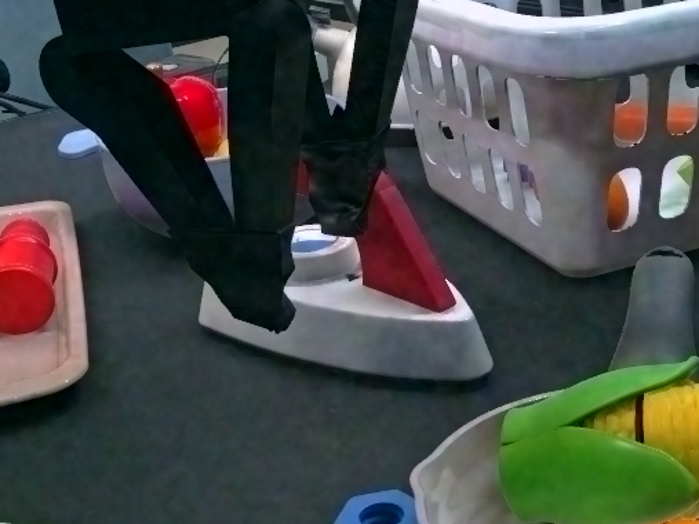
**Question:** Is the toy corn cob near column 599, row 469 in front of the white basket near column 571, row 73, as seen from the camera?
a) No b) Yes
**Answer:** b

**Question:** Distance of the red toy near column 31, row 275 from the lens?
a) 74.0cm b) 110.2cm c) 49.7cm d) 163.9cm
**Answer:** c

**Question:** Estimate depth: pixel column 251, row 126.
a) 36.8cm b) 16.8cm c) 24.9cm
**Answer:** c

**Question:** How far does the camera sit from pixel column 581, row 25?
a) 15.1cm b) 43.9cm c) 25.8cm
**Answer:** b

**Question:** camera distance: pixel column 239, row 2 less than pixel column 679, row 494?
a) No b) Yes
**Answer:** b

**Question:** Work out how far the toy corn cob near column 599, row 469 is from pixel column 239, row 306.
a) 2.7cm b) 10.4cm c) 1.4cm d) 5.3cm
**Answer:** b

